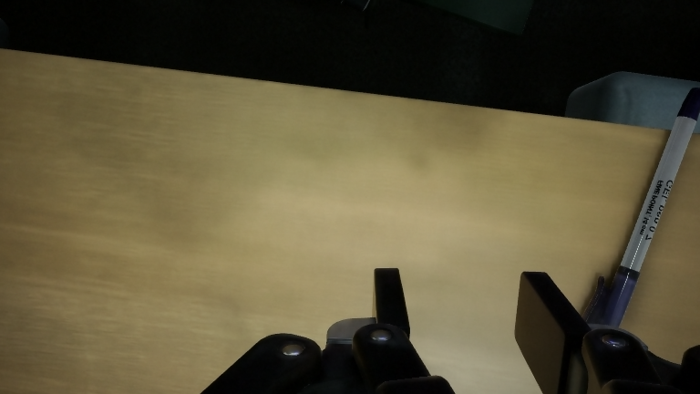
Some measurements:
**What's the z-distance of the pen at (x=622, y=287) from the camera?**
26.1cm

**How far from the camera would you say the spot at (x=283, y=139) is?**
27.5cm

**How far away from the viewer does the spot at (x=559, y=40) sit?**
99.2cm

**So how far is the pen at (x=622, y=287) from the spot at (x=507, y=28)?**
71.9cm

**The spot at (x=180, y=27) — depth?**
102.1cm

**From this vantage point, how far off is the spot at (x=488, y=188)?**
27.2cm

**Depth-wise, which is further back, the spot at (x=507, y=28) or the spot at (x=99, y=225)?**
the spot at (x=507, y=28)

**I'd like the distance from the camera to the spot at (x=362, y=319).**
13.9cm

